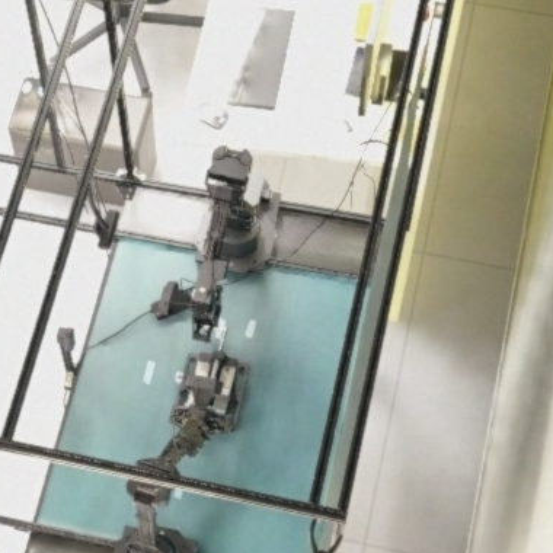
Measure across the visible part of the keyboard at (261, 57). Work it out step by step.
Actual size ~ 12.6 cm
Edges: (241, 53), (285, 63)
Apparent size = sqrt((285 - 241)**2 + (63 - 53)**2) = 45 px
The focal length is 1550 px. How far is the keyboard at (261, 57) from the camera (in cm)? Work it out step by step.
Depth = focal length * actual size / apparent size = 1550 * 12.6 / 45 = 434.0 cm
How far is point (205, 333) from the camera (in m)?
4.046
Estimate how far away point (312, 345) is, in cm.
401.6
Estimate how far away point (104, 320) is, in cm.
407.8
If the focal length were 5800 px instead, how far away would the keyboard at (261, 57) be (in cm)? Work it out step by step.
Depth = focal length * actual size / apparent size = 5800 * 12.6 / 45 = 1624.0 cm
